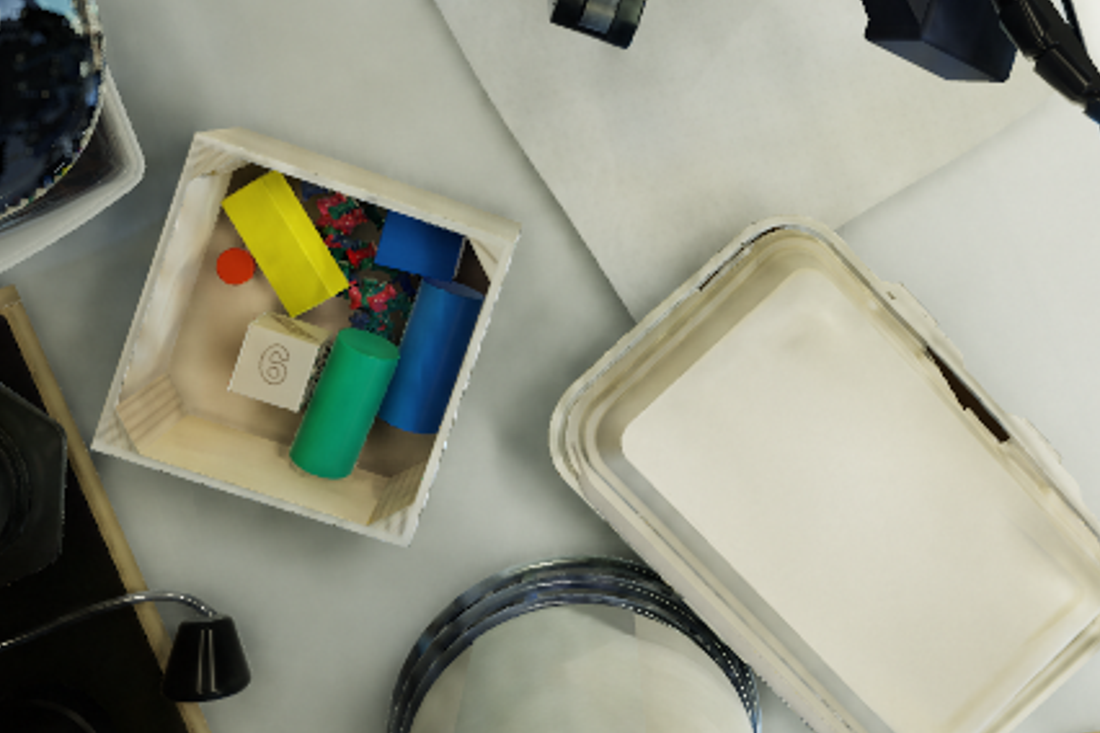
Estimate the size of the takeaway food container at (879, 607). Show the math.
Actual size ≈ 24.5 cm
Edge pixels: (661, 303), (1035, 707)
Size in pixels = sqrt((1035 - 661)^2 + (707 - 303)^2) = 551 px
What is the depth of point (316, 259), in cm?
52.6
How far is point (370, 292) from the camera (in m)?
0.540
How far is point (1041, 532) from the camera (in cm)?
51.3
